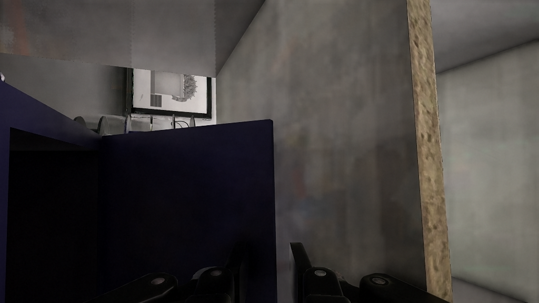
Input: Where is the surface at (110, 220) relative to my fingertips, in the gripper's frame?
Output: Left 0.112 metres, then up 0.010 metres, then forward 0.044 metres
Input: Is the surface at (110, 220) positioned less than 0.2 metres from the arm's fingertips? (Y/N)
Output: Y
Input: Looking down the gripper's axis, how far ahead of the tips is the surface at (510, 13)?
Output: About 0.083 metres
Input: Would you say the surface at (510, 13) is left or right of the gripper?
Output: Right
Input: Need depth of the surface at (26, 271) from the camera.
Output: About 0.158 metres
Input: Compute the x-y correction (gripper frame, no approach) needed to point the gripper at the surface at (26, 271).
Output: Left 0.151 metres, then down 0.016 metres
